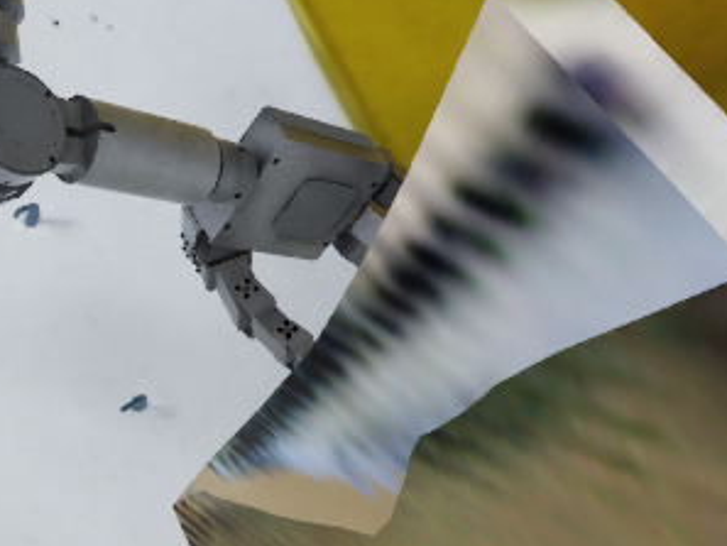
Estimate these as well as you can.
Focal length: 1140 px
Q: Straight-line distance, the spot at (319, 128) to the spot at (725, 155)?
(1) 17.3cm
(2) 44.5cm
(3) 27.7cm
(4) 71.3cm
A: 4
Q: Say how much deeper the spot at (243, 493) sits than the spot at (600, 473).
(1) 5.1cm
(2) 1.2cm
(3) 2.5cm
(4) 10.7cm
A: 4
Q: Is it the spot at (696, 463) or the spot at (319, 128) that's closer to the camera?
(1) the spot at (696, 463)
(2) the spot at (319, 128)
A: 1
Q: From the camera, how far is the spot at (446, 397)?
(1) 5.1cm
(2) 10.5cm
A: 2
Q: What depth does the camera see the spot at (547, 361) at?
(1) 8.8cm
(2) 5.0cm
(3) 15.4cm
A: 1
